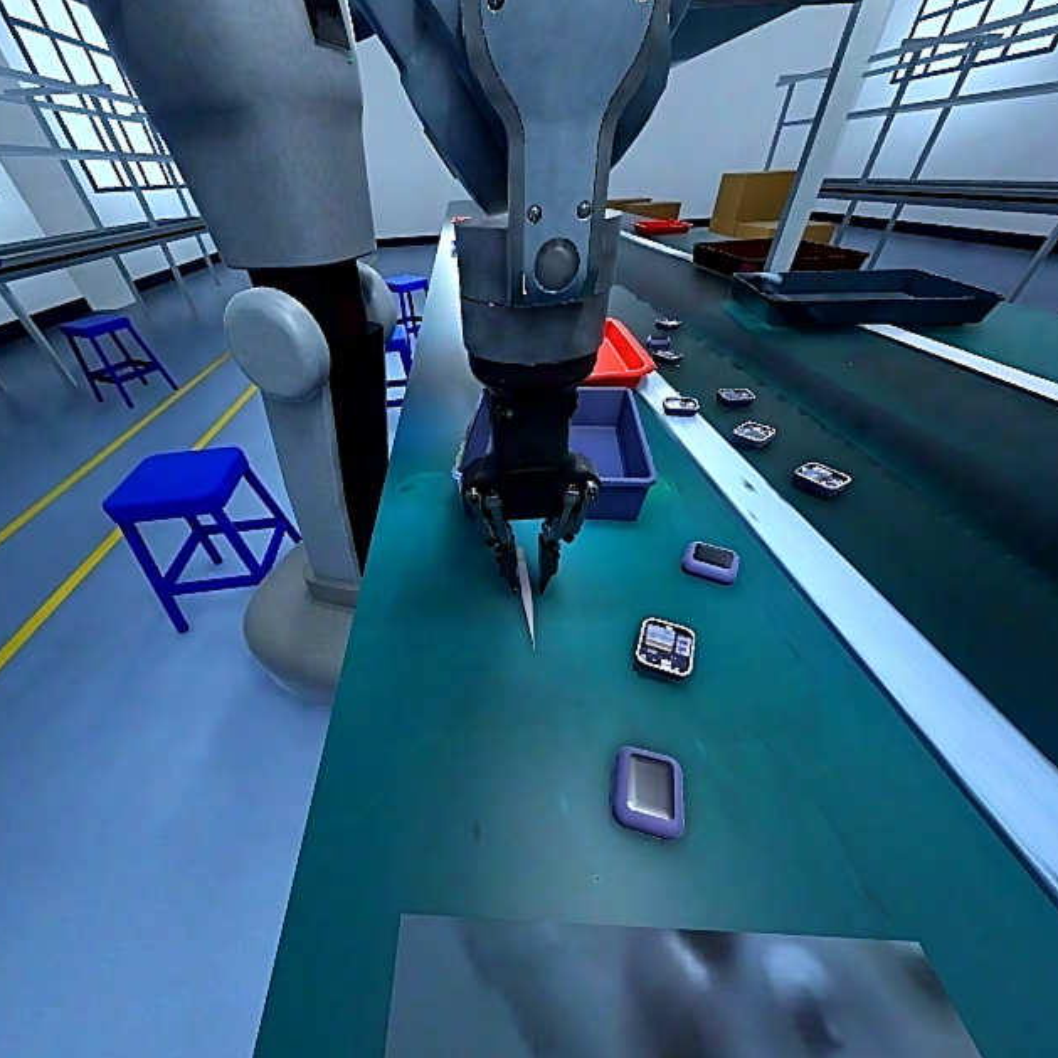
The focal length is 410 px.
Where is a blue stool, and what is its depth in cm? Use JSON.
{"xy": [152, 495], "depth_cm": 104.4}
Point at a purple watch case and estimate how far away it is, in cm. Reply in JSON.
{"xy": [722, 566], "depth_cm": 35.6}
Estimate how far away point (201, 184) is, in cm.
48.3
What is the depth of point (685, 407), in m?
0.571
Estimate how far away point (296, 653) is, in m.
0.920
